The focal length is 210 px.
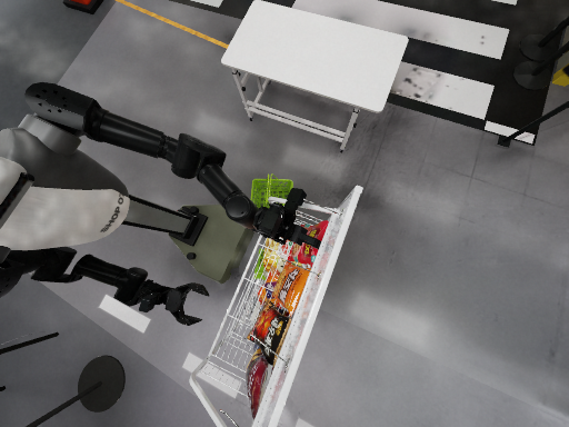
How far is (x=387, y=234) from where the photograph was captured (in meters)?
1.771

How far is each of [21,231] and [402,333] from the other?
208.6 centimetres

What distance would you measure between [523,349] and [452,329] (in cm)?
48.3

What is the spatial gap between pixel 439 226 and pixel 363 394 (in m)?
1.434

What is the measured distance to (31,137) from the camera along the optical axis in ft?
1.589

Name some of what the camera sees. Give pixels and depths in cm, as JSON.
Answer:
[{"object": "snack rack", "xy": [341, 225], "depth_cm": 40.7}]

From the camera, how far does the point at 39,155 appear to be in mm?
485

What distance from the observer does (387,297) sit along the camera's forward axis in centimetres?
166.8

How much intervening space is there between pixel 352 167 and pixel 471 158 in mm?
1031

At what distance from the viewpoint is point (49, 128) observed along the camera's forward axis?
1.644ft

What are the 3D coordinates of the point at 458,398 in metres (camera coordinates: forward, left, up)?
(1.492, -1.243, -1.322)

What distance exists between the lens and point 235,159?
2.037 metres

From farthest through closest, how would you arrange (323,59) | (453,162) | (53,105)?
1. (453,162)
2. (323,59)
3. (53,105)

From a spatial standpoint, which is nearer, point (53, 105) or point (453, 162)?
point (53, 105)

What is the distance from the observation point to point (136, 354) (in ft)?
5.701

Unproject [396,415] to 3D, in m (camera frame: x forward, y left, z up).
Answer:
(1.502, -0.803, -1.451)

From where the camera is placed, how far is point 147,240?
1.938 meters

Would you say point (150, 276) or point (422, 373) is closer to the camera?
point (422, 373)
